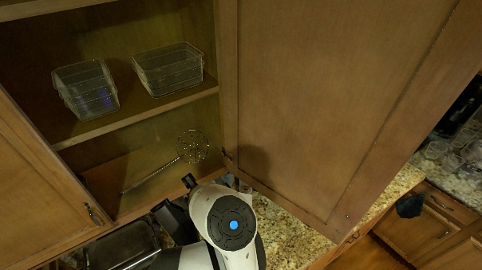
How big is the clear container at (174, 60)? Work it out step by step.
Physical size ~ 17.6 cm
Edges: (139, 78), (202, 57)
Size in pixels = sqrt((202 - 139)**2 + (78 - 57)**2) = 66 px
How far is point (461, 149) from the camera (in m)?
1.523
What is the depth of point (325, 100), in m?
0.439
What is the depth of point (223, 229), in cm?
29.6
